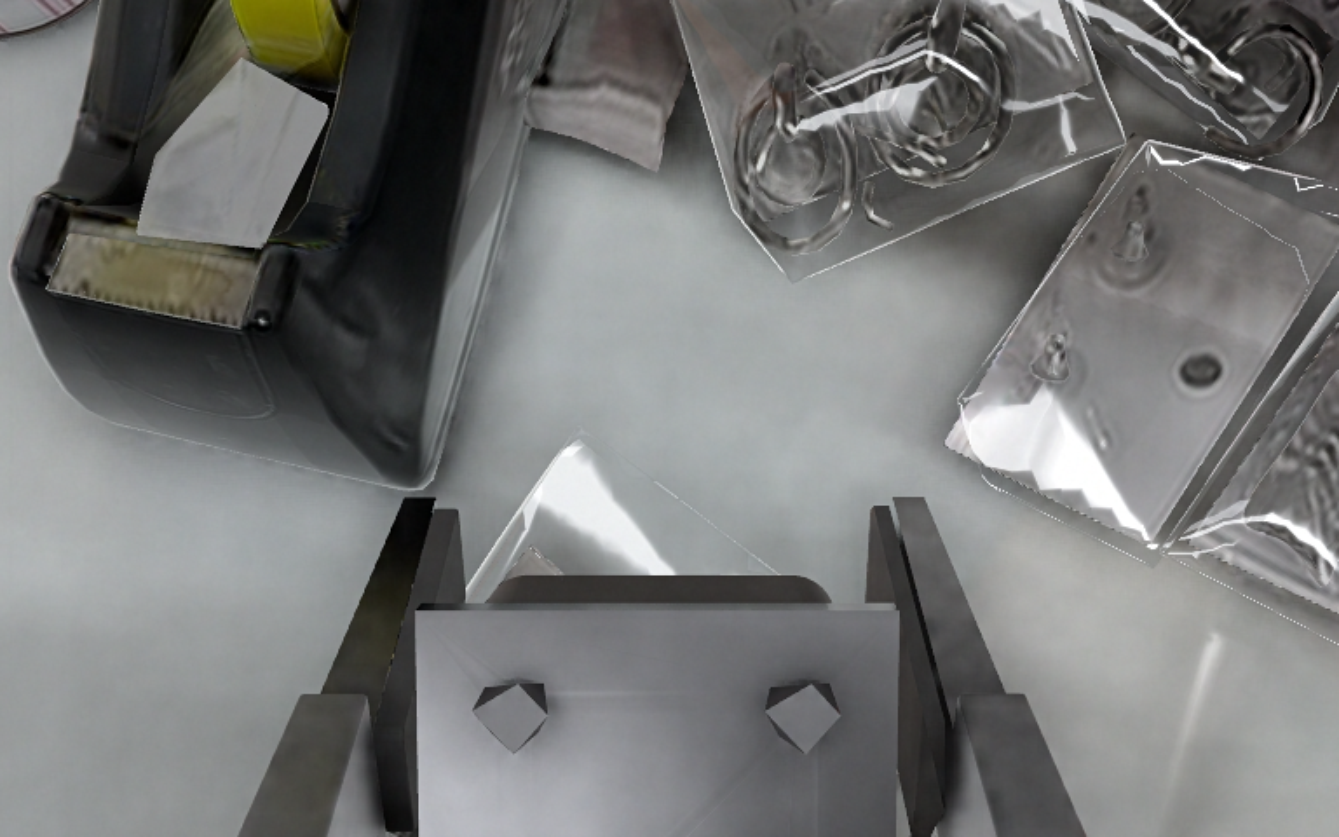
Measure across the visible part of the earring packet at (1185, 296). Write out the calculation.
Real size ≈ 6.2 cm
Edges: (1043, 514), (1270, 168)
Apparent size = √((1270 - 1043)² + (514 - 168)²) = 414 px
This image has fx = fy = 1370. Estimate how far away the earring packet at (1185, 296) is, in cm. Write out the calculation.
Distance from the camera = focal length · real size / apparent size = 1370 · 6.2 / 414 = 20.5 cm
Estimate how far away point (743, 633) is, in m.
0.08
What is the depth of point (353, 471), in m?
0.21
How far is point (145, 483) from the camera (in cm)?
21.7
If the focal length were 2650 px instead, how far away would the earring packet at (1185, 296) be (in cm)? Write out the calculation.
Distance from the camera = focal length · real size / apparent size = 2650 · 6.2 / 414 = 39.7 cm
